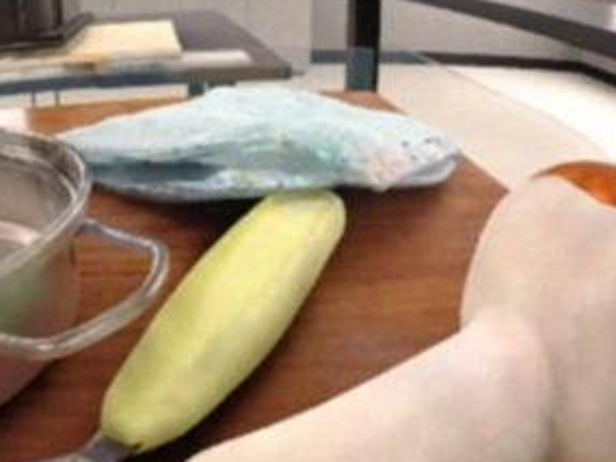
The mushroom at pixel <576, 311> and the spot at pixel <318, 160>: distance (inches)?
distance from the mushroom at pixel <576, 311> to the spot at pixel <318, 160> is roughly 3.3 inches
More than 2.6 inches between the camera and the light blue folded towel at pixel <288, 143>?
yes
how far the spot at pixel <547, 363> from the light blue folded towel at pixel <288, 143>
Give it in inches.
Measured in 3D, the distance from the spot at pixel <547, 363> to the light blue folded towel at pixel <288, 143> is 3.5 inches.
Depth order question: does the spot at pixel <517, 458> come after the spot at pixel <72, 275> going away from the camera?
no
The mushroom at pixel <576, 311> is it farther from camera than the spot at pixel <264, 277>?
no
Depth to the spot at pixel <547, 363>, please. Give it in inches.
Measured from the camera, the spot at pixel <547, 363> is 2.4 inches away.
Compute the norm of the vector from the spot at pixel <601, 223> to the spot at pixel <264, 277>. Give it in inches.
The estimated distance from the spot at pixel <264, 277> to the spot at pixel <601, 223> is 2.4 inches.
Is the spot at pixel <601, 223> further away from the camera than the spot at pixel <318, 160>?
no
